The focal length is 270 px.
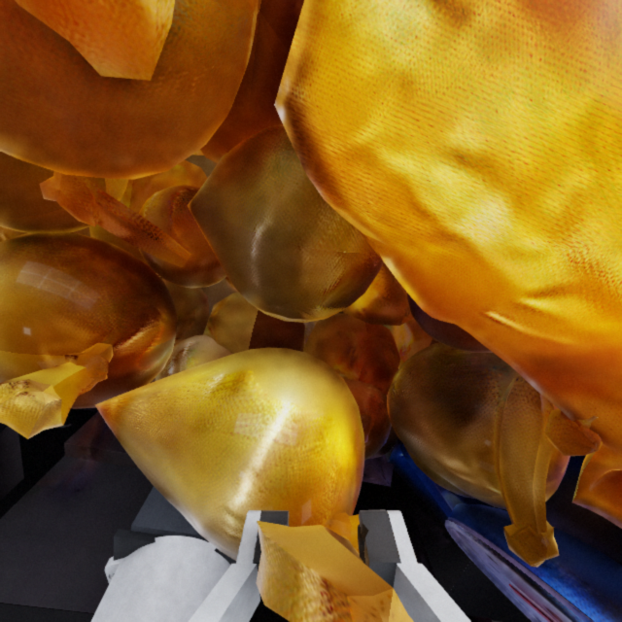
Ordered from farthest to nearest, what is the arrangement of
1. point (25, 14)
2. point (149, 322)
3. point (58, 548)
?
point (58, 548)
point (149, 322)
point (25, 14)

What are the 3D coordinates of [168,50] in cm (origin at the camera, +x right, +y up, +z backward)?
(-3.6, 6.5, -6.8)

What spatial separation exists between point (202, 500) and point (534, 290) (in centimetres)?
14.9

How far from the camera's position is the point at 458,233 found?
0.254ft

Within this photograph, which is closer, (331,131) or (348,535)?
(331,131)

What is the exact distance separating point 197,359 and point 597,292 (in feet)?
0.80

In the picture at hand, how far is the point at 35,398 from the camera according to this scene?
98 millimetres

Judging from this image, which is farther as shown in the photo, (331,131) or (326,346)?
(326,346)

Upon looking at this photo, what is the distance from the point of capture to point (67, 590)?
66.7 centimetres

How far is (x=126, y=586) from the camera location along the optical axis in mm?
305

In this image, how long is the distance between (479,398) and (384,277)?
0.11 metres

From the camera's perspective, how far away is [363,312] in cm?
25.3

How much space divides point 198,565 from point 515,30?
1.594 feet

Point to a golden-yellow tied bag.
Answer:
(186, 424)

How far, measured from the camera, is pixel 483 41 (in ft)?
0.22

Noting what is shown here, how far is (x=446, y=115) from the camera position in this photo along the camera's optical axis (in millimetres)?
70

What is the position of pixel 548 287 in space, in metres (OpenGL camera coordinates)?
(0.069, 0.007, -0.079)

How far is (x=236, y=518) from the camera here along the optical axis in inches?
4.49
